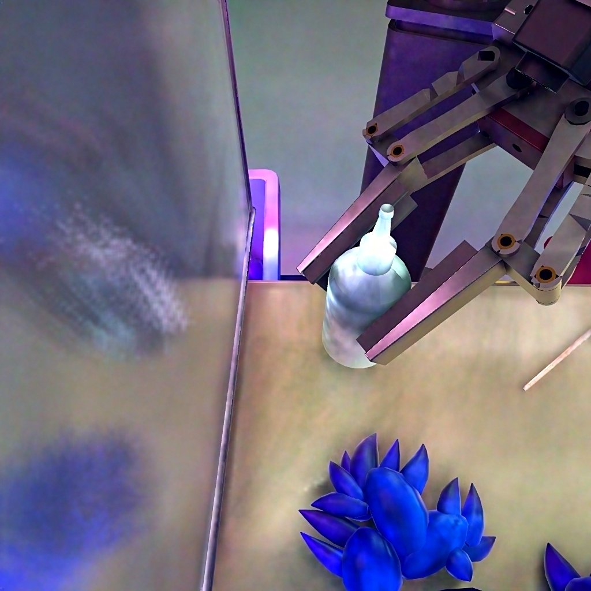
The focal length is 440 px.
(1) What's the z-distance of the bottle nozzle @ x=373, y=258 from the camera (cm)? A rough figure will do. Number only.
Solution: 18
(2) what is distance between pixel x=234, y=353 and the bottle nozzle @ x=373, y=258
Report lengths in cm. A rough figure will do. Number only.
Solution: 12
(3) From where this photo was taken, how far away is the thin pale stick @ x=548, y=367 (cm)? A rough figure will do. Number only.
Solution: 26
(4) Work out which of pixel x=165, y=86 and pixel x=448, y=130 is closer to the camera.
Solution: pixel x=165, y=86
(5) What depth does the camera see pixel x=516, y=26 at (cm)? A rough figure will do. Number only.
Solution: 17
(6) Find the depth of pixel x=62, y=385. Report lengths in cm. A rough figure will do. Number only.
Solution: 7
(7) Is pixel x=412, y=15 farther from the camera than pixel x=74, y=122, or is it the other way around?
Solution: pixel x=412, y=15
(8) Depth to pixel x=234, y=353, please. Report lengths in cm. A rough figure will do. Number only.
Solution: 26
